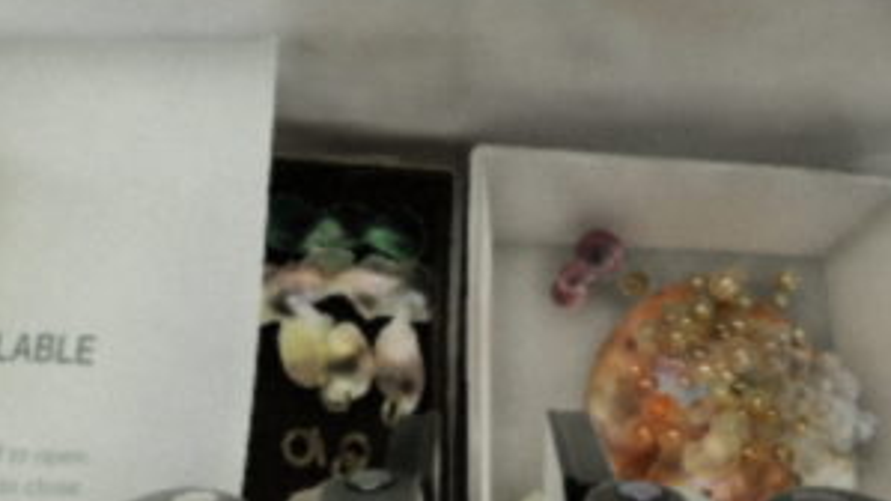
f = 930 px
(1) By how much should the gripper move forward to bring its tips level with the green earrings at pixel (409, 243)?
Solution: Estimated 7.3 centimeters.
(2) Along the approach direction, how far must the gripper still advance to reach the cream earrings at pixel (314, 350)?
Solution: About 5.6 centimeters.
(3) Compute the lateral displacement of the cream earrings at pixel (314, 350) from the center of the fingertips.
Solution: Probably 3.8 centimeters to the left.
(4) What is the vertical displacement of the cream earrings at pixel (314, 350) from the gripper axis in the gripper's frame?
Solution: Offset is 0.9 centimeters up.
